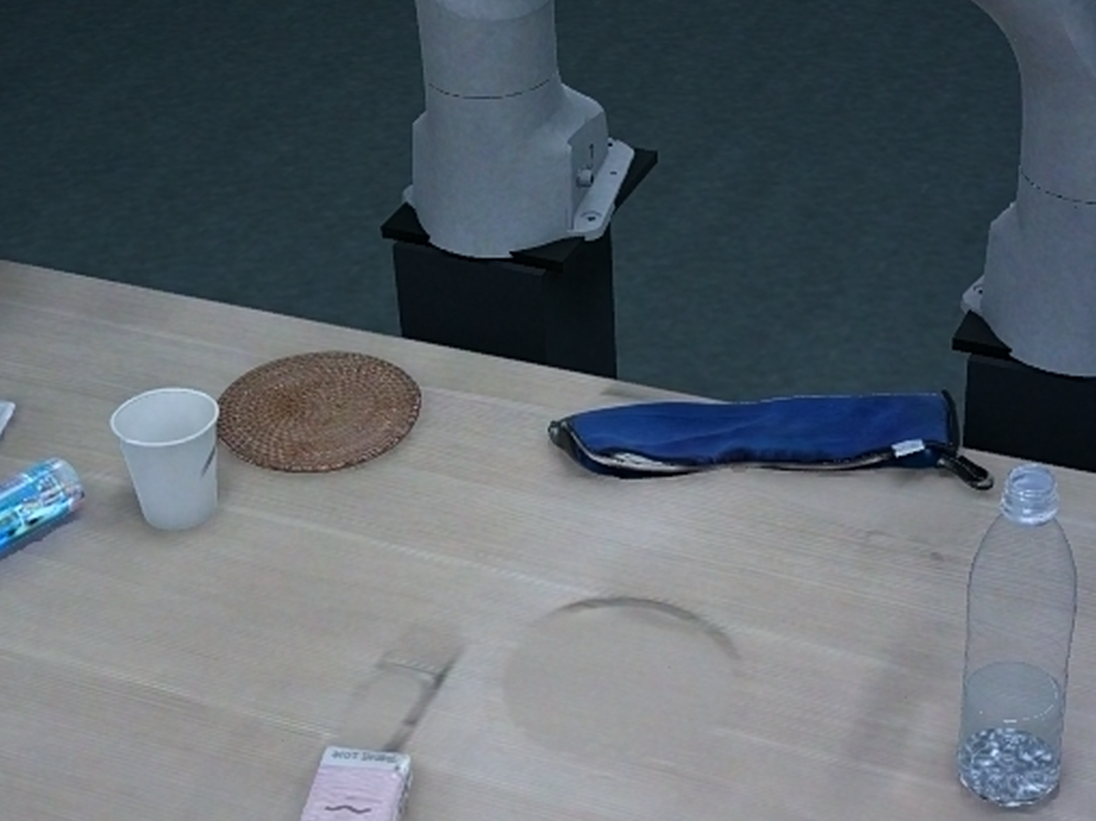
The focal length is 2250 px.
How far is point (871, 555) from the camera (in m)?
1.527
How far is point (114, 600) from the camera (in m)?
1.529
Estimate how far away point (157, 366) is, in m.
1.770
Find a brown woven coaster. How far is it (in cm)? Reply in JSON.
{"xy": [261, 418], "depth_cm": 169.4}
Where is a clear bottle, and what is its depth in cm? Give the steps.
Pixel: (1021, 553)
Edges: (967, 631), (1072, 638)
Apparent span = sqrt((1072 - 967)**2 + (638 - 631)**2) = 105 px
Physical span ~ 5.8 cm
Depth = focal length * physical span / apparent span = 2250 * 5.8 / 105 = 124.3 cm
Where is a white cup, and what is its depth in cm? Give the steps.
Pixel: (162, 426)
Edges: (164, 389), (164, 528)
Apparent span = 528 - 389 = 139 px
Physical span ~ 9.9 cm
Depth = focal length * physical span / apparent span = 2250 * 9.9 / 139 = 160.3 cm
